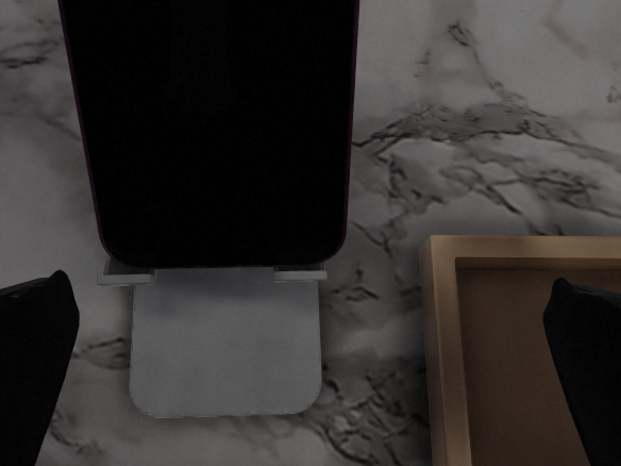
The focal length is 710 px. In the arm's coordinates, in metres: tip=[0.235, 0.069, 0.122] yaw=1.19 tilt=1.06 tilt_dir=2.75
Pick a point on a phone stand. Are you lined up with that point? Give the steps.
Phone stand: at (272, 331)
Where the gripper would land, going straight down: (292, 356)
Offset right in the image ≈ -0.007 m
Offset up in the image ≈ 0.008 m
Image right, in the arm's axes = (cos(yaw), sin(yaw)) = (cos(1.19), sin(1.19)) = (0.372, 0.928)
Image up, in the arm's axes = (-sin(yaw), cos(yaw)) = (-0.928, 0.372)
Move = offset right × image right + offset up × image up = -0.007 × (0.372, 0.928) + 0.008 × (-0.928, 0.372) = (-0.010, -0.004) m
New position = tip + move = (0.235, 0.069) + (-0.010, -0.004) = (0.225, 0.065) m
Length of the move = √((-0.010)² + (-0.004)²) = 0.011 m
Lined up (within 0.02 m)? 0.011 < 0.02, so yes
